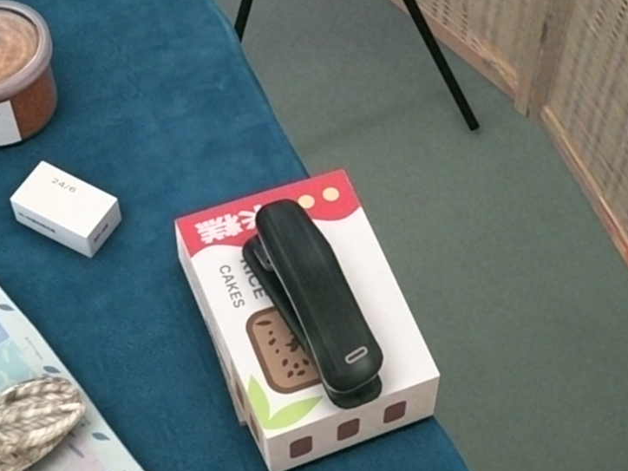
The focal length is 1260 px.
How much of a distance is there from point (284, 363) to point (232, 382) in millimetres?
51

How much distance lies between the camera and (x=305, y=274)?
0.72 metres

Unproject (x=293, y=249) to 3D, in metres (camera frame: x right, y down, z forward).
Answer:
(-0.012, 0.008, 0.726)

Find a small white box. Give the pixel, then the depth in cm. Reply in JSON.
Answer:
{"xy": [77, 210], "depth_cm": 84.1}

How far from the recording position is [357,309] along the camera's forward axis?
71.4 cm

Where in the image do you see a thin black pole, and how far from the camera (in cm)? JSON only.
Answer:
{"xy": [464, 105], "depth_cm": 192.7}

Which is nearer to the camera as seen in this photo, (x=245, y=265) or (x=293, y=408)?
(x=293, y=408)

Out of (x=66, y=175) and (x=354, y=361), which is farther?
(x=66, y=175)

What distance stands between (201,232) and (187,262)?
23mm

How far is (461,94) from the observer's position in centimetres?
192.2

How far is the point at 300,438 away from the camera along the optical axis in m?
0.73

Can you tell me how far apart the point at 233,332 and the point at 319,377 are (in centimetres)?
6.3

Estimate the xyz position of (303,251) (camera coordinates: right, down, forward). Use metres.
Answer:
(-0.006, 0.009, 0.726)

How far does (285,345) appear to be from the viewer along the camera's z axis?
0.75 metres

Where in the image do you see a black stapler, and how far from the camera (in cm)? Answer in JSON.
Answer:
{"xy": [297, 256], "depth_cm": 72.4}

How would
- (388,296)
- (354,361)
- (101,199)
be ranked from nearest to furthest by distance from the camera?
(354,361)
(388,296)
(101,199)

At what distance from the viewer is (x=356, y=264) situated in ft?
2.55

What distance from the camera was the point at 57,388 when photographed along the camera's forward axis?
729mm

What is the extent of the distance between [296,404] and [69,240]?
216 mm

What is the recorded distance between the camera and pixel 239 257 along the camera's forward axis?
78.1 centimetres
